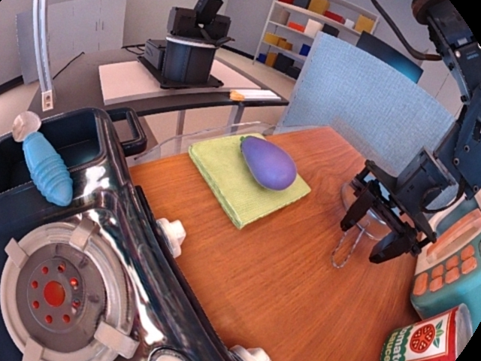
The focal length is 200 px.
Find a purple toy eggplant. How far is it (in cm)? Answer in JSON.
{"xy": [268, 168], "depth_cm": 16.4}
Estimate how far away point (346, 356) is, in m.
0.099
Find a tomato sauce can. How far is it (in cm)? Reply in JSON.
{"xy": [388, 340], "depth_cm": 10.2}
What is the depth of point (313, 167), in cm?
25.3
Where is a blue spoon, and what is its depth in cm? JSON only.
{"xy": [55, 186], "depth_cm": 8.3}
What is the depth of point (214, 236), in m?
0.154
